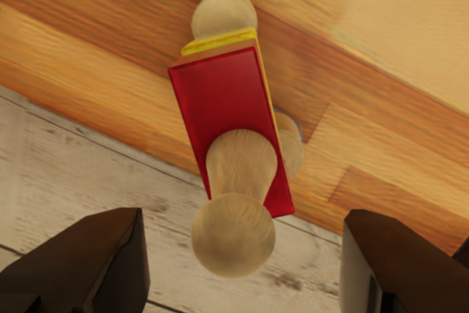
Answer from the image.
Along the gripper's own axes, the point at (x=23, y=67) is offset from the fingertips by 0.131 meters to the left, 0.026 meters up and 0.164 meters forward.
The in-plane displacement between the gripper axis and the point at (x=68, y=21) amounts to 0.101 meters to the left and 0.050 meters up.
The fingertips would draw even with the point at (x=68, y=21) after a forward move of 0.162 meters.
